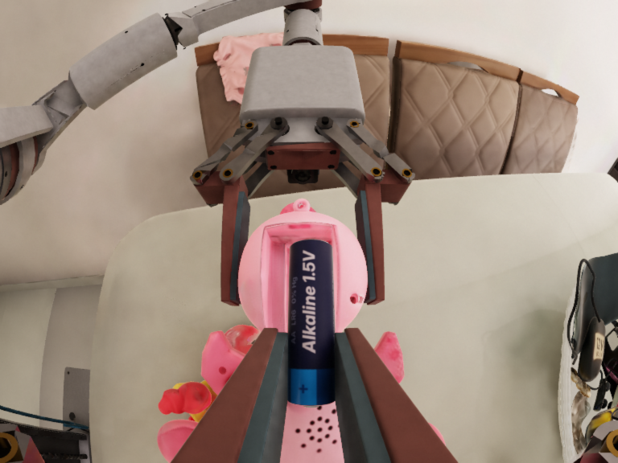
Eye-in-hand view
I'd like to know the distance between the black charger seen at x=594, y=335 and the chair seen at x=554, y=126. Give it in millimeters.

Around 867 mm, point to point.

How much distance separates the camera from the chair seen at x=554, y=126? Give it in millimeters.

Approximately 625 mm.

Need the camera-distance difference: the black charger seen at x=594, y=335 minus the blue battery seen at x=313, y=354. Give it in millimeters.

Approximately 109 mm.

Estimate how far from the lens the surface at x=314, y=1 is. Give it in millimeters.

Estimated at 219 mm.

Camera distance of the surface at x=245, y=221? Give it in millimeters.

That's 148 mm.

